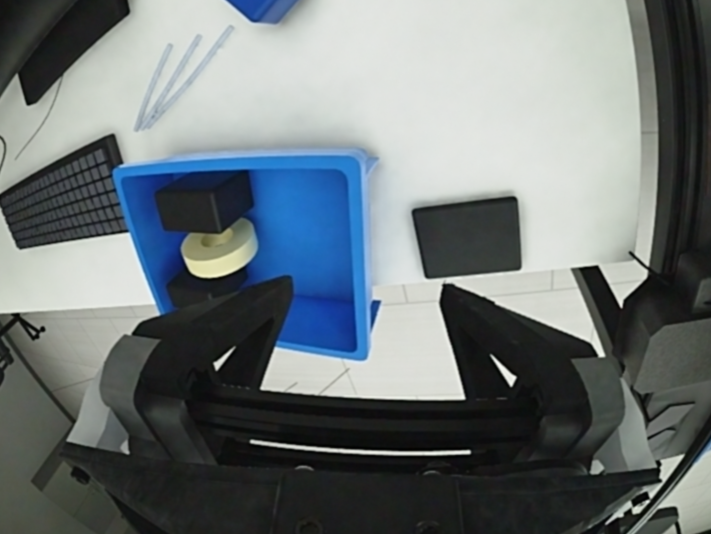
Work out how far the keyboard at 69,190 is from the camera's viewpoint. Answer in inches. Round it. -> Around 15 in.
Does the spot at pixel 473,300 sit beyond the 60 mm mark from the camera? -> Yes.
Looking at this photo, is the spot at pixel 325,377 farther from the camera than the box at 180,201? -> Yes.
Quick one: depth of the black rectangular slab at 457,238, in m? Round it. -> Close to 0.30 m.
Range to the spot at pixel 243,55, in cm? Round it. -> 26 cm or so.
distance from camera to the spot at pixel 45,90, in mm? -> It's about 313 mm away.
